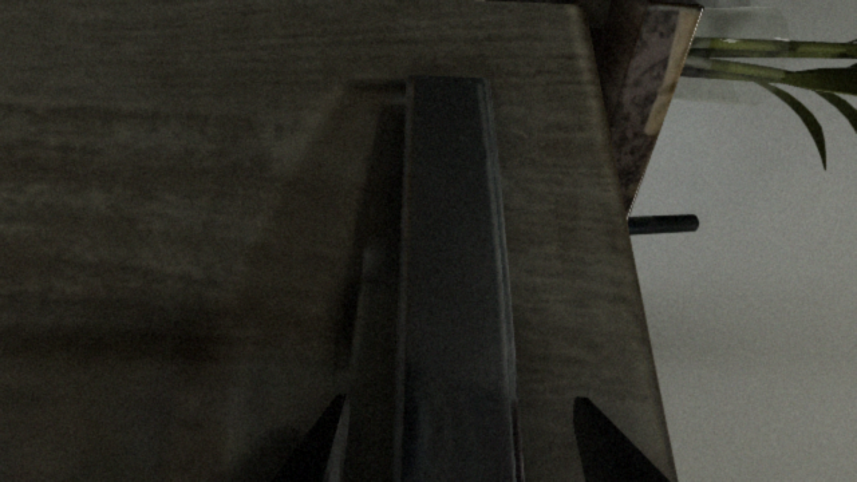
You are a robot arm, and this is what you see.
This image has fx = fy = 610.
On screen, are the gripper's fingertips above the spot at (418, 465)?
Yes

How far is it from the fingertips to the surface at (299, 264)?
56 mm

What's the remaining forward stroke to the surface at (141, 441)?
7 mm

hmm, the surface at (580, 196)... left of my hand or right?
Right

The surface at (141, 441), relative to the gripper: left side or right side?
Left

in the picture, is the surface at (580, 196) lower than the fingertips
No

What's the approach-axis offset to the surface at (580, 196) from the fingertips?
60 mm

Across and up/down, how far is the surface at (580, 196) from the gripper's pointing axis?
Right by 34 mm, then up by 19 mm

